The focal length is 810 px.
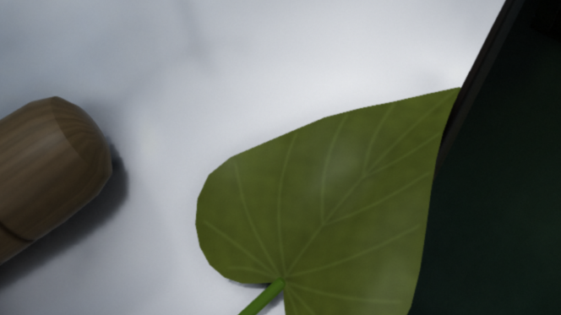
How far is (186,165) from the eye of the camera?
0.644 feet

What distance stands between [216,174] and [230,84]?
0.025m

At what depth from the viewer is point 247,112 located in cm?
19.7

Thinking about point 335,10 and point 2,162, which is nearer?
point 2,162

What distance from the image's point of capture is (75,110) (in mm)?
181

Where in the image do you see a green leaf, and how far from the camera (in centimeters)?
(296, 191), 18.1 centimeters

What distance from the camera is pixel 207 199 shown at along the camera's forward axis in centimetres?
18.8

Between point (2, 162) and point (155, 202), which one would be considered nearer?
point (2, 162)

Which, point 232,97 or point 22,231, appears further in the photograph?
point 232,97

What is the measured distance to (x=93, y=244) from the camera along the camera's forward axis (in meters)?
0.196

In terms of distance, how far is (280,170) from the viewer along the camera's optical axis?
18.4 centimetres

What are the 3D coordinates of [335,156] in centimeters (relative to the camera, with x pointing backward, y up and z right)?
(-18.1, 0.0, 1.2)

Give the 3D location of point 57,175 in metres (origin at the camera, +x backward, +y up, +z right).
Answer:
(-0.172, -0.004, -0.048)

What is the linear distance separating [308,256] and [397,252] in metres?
0.021

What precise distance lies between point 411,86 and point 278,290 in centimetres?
5.7

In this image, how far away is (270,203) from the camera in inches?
7.20

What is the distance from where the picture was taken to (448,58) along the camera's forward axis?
0.630 feet

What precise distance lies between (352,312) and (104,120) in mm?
80
